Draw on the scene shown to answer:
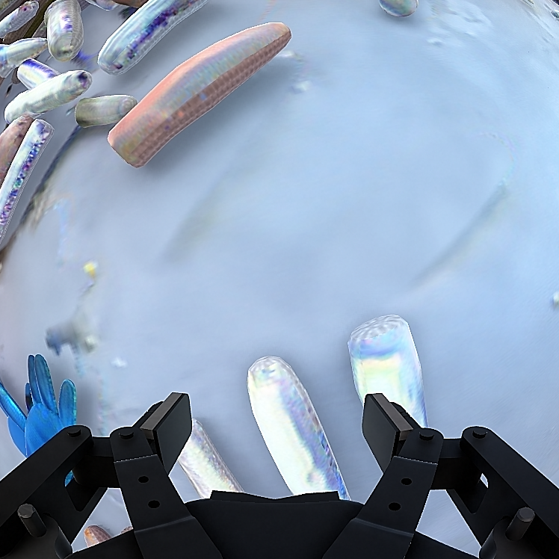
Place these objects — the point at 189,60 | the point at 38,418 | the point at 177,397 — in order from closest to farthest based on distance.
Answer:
the point at 177,397 < the point at 189,60 < the point at 38,418

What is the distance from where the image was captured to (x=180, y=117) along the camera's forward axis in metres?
0.18

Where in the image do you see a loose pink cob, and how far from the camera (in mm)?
(234,56), 161 mm

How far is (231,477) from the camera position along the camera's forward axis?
0.19 meters

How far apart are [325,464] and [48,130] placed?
1.276 ft

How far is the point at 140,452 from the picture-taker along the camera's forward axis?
63 mm

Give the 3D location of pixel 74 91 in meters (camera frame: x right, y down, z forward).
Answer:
(-0.184, -0.170, 0.163)

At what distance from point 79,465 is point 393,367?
0.17 m

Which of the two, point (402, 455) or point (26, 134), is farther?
point (26, 134)

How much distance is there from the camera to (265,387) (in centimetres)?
17.8

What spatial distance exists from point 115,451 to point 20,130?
31.5 cm

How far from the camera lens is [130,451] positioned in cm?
6.3

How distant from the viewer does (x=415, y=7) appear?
181 millimetres

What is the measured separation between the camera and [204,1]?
7.13 inches

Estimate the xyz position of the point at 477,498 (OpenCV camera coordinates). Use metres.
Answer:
(0.063, 0.070, 0.053)

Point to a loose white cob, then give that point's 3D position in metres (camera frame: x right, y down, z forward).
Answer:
(302, 471), at (0.017, 0.140, 0.172)

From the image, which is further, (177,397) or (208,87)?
(208,87)

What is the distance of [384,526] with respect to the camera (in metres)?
0.03

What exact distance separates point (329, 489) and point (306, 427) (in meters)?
0.06
